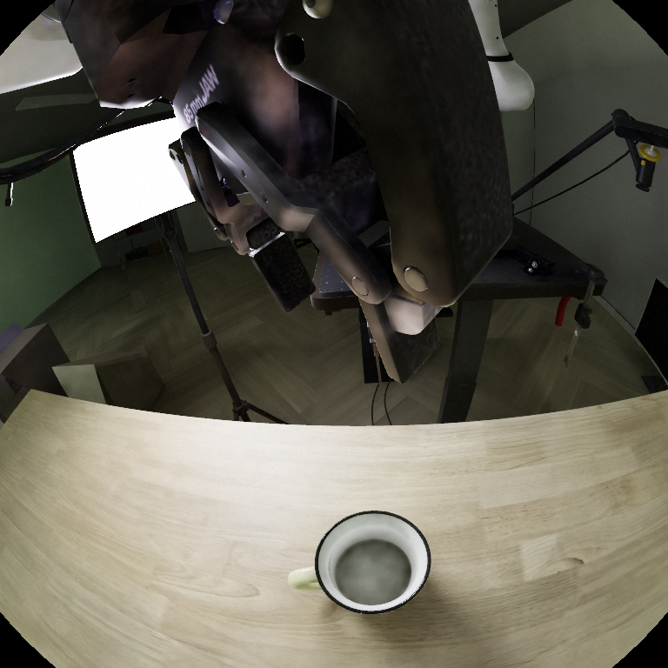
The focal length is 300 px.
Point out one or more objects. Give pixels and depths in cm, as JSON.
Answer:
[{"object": "tripod stand", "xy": [169, 231], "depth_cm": 52.8}, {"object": "white cup", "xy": [367, 581], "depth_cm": 23.0}]

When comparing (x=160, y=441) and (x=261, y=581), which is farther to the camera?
(x=160, y=441)

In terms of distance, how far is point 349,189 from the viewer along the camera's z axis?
0.064m

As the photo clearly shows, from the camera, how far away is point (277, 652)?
0.567 feet

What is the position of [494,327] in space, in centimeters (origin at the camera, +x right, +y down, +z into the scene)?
(100.1, -4.1, 168.5)

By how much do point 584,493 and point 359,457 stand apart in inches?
12.62

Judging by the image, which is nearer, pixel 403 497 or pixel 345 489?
pixel 403 497

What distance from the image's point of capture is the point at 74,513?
28.8 centimetres

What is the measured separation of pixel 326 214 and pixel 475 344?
69.4 cm

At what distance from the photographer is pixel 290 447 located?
0.399 meters

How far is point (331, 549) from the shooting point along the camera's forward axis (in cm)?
22.1

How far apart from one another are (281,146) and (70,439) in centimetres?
68.4

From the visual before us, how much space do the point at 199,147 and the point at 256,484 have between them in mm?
383

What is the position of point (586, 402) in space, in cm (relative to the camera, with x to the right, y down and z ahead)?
(125.9, 34.0, 109.1)

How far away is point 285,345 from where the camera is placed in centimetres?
178.6

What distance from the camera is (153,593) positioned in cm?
21.5

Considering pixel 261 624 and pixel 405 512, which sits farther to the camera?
pixel 405 512

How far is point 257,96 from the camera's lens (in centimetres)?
4.8
